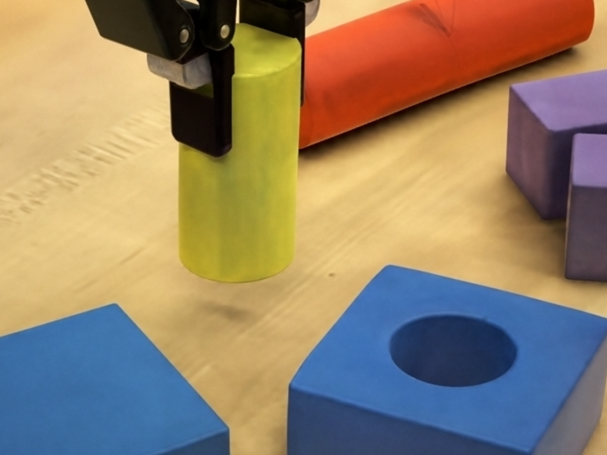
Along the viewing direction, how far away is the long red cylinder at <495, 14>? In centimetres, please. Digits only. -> 84.4
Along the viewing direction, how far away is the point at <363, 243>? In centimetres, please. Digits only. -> 75.3
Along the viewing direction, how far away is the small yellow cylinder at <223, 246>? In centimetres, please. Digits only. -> 67.7
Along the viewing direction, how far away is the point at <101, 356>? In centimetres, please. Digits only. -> 62.5
